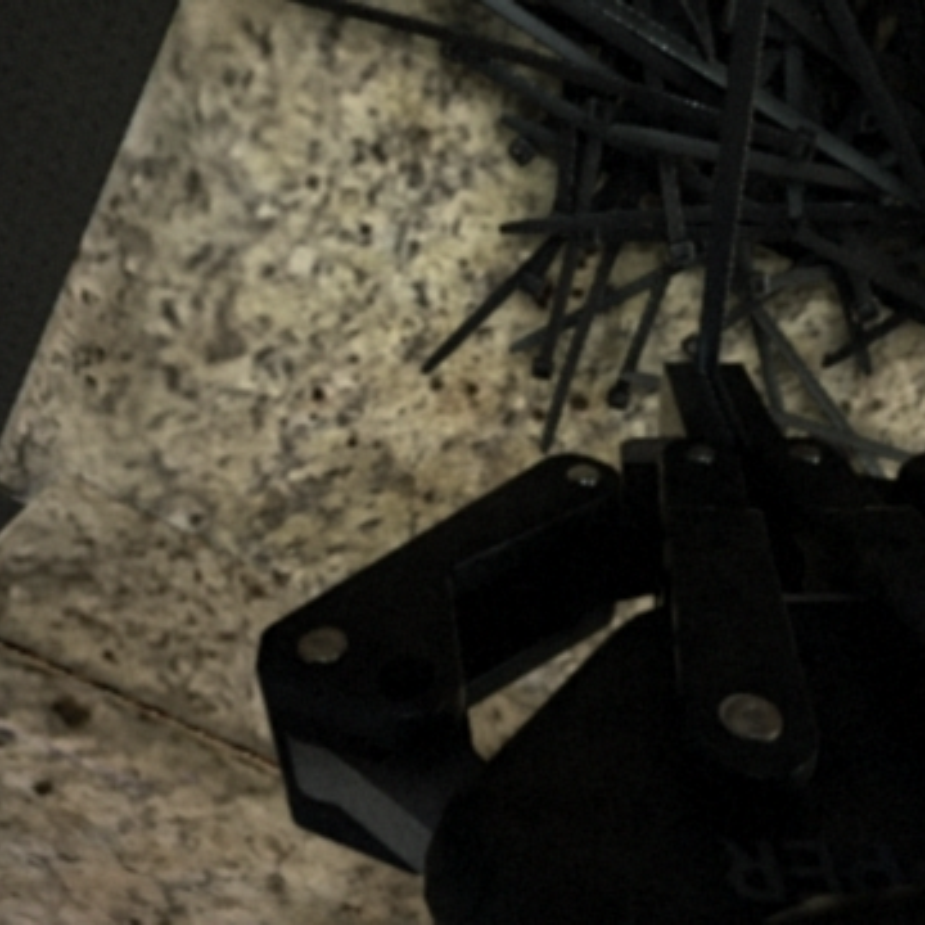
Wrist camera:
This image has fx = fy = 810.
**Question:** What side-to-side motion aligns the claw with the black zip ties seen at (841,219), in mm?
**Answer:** For the black zip ties seen at (841,219): 51 millimeters right.

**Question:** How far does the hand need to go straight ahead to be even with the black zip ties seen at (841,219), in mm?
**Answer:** Estimated 83 millimeters.

